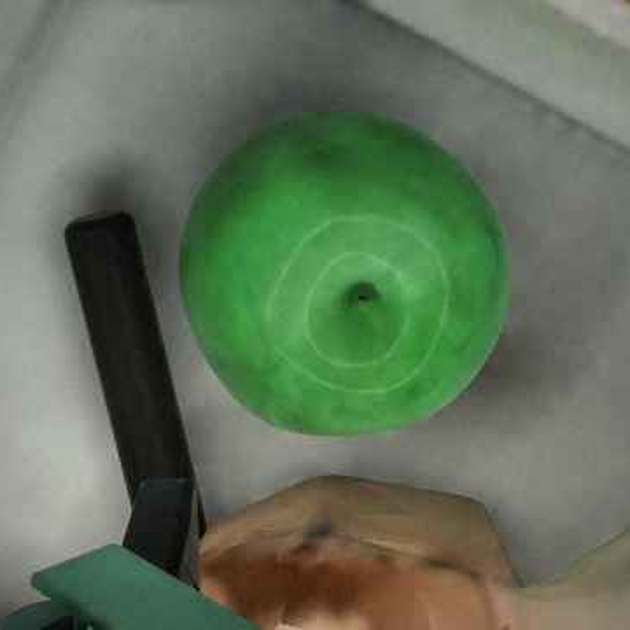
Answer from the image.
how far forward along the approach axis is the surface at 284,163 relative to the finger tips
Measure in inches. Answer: 3.9 in
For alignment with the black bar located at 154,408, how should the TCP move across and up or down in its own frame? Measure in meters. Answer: 0.064 m to the left, 0.034 m down
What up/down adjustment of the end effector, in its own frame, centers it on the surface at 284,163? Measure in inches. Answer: 1.4 in up
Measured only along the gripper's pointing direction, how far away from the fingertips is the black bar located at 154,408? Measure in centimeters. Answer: 13.7 cm
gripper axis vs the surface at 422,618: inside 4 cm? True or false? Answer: false
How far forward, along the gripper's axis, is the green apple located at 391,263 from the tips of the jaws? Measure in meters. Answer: 0.086 m
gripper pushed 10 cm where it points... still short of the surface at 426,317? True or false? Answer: false
